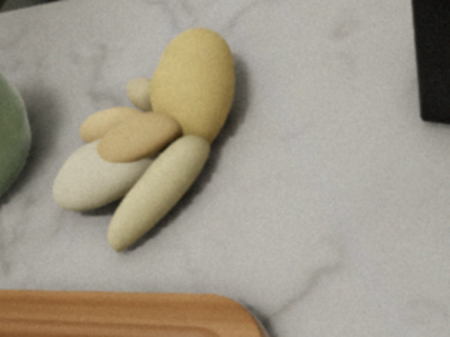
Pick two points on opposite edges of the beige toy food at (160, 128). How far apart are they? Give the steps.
True size ~ 10.6 cm
Edges: (86, 209), (231, 53)
Size in the image = sqrt((231 - 86)**2 + (209 - 53)**2) = 213 px
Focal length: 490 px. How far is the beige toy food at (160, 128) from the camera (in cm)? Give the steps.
Depth = focal length * true size / size in the image = 490 * 10.6 / 213 = 24.4 cm
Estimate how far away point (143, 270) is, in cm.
22.4
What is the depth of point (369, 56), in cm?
25.1
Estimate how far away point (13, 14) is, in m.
0.415
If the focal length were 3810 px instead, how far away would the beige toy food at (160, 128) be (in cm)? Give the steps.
Depth = focal length * true size / size in the image = 3810 * 10.6 / 213 = 189.6 cm
